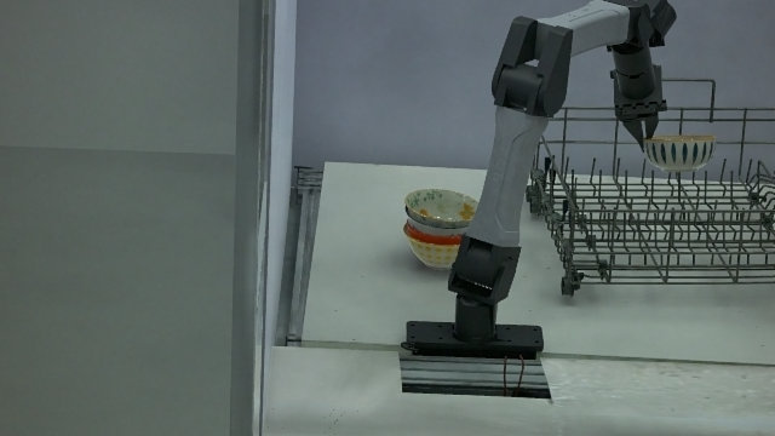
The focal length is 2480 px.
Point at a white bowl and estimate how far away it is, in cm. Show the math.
Pixel: (698, 147)
Edges: (645, 153), (714, 153)
Size in pixels = 714 - 645 = 69 px
Real size ≈ 10.5 cm
Distance = focal length · real size / size in pixels = 2480 · 10.5 / 69 = 377.4 cm
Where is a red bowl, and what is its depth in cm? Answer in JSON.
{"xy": [453, 240], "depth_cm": 383.0}
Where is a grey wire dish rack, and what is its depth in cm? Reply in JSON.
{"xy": [539, 196], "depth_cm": 408.0}
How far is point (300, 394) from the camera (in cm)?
345.8
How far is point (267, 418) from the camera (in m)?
3.39
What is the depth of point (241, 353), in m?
3.20
